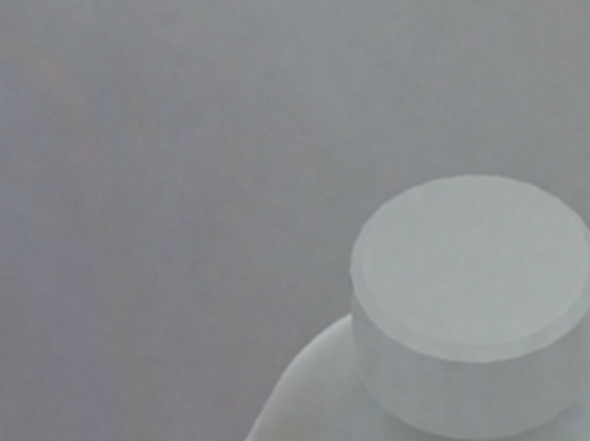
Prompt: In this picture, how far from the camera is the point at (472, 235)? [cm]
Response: about 35.5 centimeters

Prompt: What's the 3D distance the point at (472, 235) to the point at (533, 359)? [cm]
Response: about 1.9 centimeters

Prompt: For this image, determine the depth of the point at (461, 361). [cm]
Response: about 34.3 centimeters

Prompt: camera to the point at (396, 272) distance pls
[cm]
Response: about 35.1 centimeters

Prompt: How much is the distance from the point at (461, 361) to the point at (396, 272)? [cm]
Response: about 1.5 centimeters

